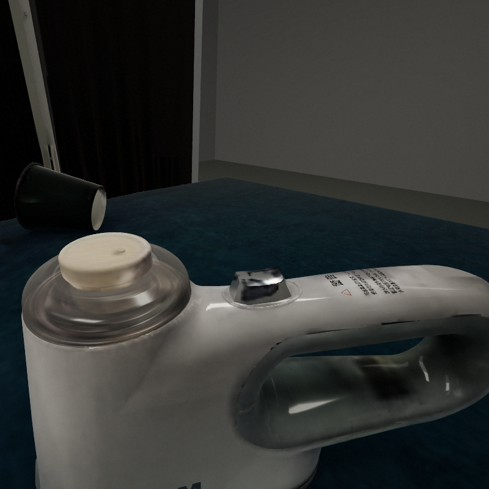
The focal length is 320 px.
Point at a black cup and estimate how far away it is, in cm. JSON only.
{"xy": [41, 195], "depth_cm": 39.2}
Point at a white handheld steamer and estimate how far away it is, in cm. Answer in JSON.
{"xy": [129, 368], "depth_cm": 9.5}
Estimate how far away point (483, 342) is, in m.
0.125
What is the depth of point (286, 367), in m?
0.152
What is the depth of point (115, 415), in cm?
9.9
